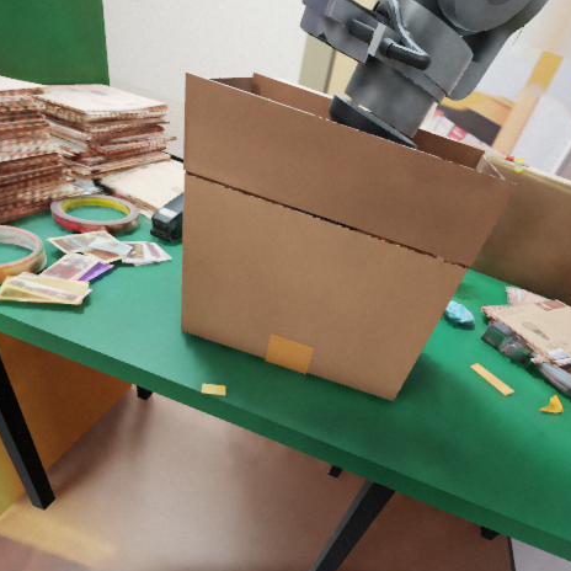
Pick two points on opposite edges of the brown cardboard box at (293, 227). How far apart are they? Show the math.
True span ≈ 22.1 cm
Opposite edges: (183, 190), (458, 284)
Span in pixels = sqrt((458 - 183)^2 + (284 - 190)^2) = 291 px
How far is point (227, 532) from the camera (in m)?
0.90
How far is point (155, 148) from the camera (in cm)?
61.5
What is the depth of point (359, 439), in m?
0.32
